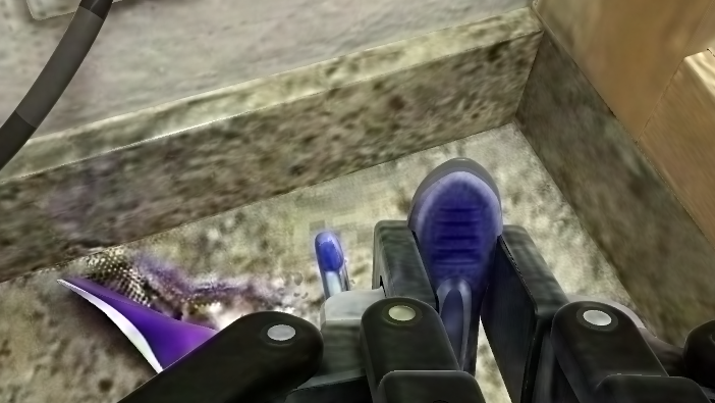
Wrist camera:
The camera sees the black power cord at pixel (94,15) at a depth of twenty-three centimetres.
In this image, the depth of point (542,290) is roughly fourteen centimetres.
When point (422,152) and point (45,206) are compared by distance to the camera, the closer is point (45,206).
Point (446,230) has a depth from the camera of sixteen centimetres.
The vector from the black power cord at pixel (94,15) to point (365,136) has a length of twenty-three centimetres.
From the viewpoint of this photo, point (558,267) is forty-five centimetres away.
A string stretched from point (446,230) to point (422,152) would measure thirty-three centimetres.
